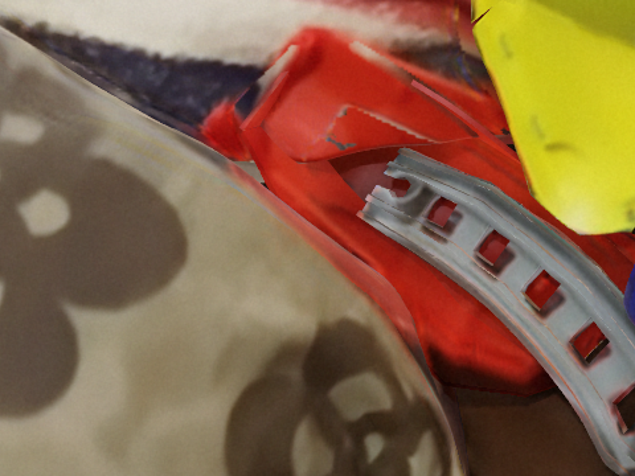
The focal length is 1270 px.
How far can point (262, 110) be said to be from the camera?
1.265 feet

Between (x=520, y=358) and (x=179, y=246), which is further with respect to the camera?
(x=520, y=358)

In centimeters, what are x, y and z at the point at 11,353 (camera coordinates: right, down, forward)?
(-6.6, 2.5, 27.3)

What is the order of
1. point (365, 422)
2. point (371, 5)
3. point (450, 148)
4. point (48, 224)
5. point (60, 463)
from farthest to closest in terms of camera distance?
point (450, 148), point (371, 5), point (365, 422), point (48, 224), point (60, 463)

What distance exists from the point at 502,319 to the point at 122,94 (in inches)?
5.17

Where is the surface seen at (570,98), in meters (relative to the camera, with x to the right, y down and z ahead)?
(0.071, -0.039, 0.359)

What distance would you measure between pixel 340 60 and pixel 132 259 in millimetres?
115

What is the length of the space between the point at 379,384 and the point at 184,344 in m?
0.06

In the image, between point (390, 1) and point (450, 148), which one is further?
point (450, 148)

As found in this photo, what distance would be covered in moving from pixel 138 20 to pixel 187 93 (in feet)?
0.09

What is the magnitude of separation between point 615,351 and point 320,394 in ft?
0.32

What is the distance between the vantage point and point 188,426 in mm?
282

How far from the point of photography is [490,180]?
39.5cm

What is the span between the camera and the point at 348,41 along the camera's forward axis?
376 millimetres

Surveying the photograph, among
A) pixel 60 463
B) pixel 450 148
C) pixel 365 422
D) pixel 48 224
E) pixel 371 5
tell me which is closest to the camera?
pixel 60 463

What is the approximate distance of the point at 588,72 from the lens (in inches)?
14.31

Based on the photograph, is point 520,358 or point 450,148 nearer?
point 520,358

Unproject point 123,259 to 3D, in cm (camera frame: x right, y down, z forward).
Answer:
(-4.4, 0.5, 29.2)

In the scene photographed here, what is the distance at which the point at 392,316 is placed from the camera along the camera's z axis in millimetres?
351

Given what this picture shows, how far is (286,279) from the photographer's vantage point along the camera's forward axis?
314mm

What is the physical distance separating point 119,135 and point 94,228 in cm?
3.3

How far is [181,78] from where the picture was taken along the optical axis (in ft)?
1.25

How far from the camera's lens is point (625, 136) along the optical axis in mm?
353
